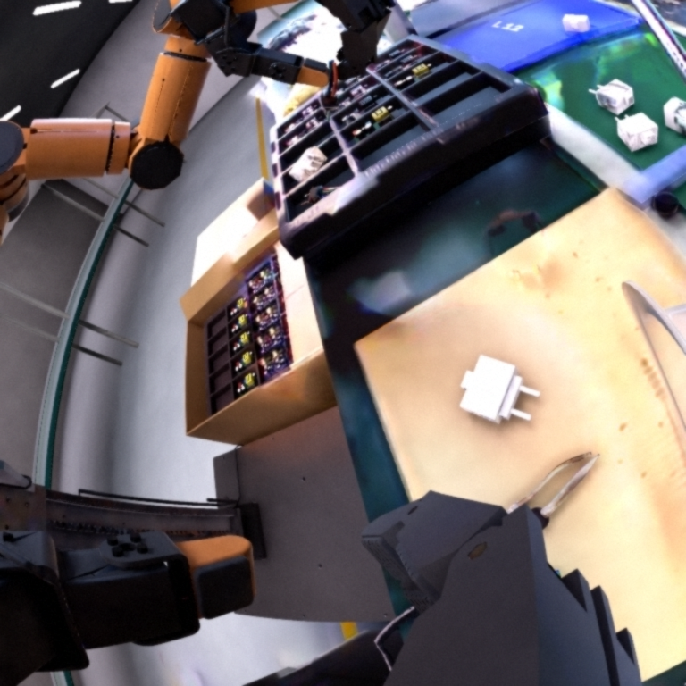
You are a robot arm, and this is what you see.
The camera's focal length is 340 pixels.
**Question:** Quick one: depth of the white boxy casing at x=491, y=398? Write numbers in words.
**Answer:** Two hundred thirty millimetres.

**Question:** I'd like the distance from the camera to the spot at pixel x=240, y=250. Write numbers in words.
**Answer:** Nine hundred sixty-seven millimetres.

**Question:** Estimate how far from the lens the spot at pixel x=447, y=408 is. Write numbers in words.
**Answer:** Two hundred seventy-six millimetres.

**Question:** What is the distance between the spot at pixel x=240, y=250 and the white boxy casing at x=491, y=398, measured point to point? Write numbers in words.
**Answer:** Nine hundred nine millimetres.

